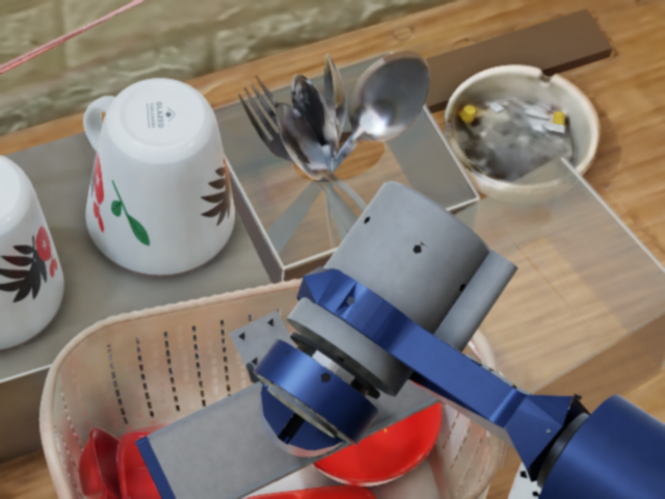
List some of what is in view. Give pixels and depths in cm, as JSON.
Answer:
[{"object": "fork", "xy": [275, 145], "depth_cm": 120.2}, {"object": "rooster mug", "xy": [149, 149], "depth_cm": 109.5}]

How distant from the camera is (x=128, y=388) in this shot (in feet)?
3.84

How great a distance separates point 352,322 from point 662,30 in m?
0.64

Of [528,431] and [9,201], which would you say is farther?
[9,201]

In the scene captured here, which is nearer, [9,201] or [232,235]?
[9,201]

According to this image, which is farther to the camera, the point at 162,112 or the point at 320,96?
the point at 320,96

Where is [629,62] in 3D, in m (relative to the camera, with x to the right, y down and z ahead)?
(0.193, -0.121, 1.377)

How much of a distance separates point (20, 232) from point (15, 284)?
1.34 inches

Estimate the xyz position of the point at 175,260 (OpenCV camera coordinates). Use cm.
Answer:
(-8.6, 0.6, 115.2)

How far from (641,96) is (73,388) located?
44.4cm

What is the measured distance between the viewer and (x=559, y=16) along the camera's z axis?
139.6 cm

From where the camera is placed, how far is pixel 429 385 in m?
0.84

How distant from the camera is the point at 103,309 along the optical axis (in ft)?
3.76

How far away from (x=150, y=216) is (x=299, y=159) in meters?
0.11

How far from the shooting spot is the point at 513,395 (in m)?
0.81

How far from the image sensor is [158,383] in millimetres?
1174

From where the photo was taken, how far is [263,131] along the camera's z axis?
119.6 centimetres

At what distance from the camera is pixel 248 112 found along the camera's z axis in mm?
1188
